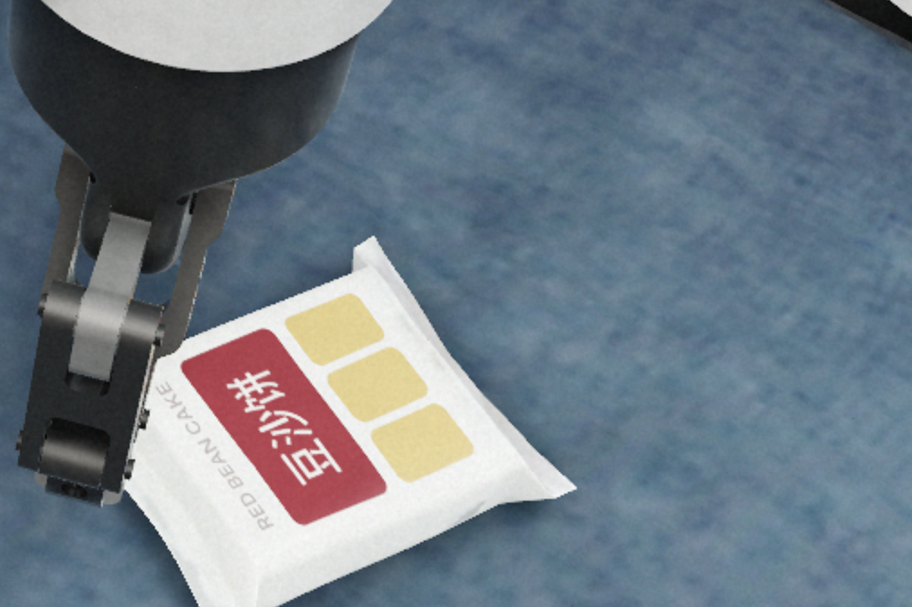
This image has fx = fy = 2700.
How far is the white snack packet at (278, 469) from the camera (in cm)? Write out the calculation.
True size ≈ 9.4 cm
Opposite edges: (160, 535), (461, 369)
Size in the image = √((461 − 160)² + (535 − 369)²) = 344 px
Depth = focal length × true size / size in the image = 2700 × 9.4 / 344 = 73.8 cm
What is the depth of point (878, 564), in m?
0.742
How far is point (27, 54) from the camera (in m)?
0.566
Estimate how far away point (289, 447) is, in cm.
70.9
